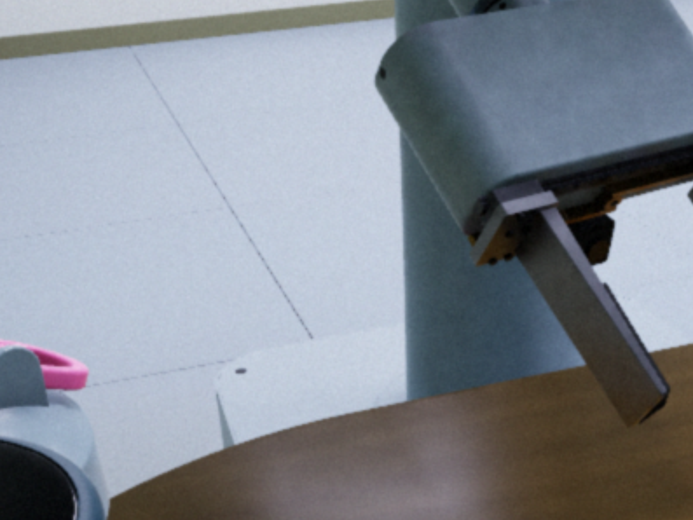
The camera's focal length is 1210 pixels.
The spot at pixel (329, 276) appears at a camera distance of 2.408 m.
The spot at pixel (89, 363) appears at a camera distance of 2.116 m.
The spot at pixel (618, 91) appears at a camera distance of 0.525 m.
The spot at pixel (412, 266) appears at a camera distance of 1.057 m.
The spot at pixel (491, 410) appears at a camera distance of 0.641 m.
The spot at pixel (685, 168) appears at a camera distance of 0.543 m.
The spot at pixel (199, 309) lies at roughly 2.299 m from the camera.
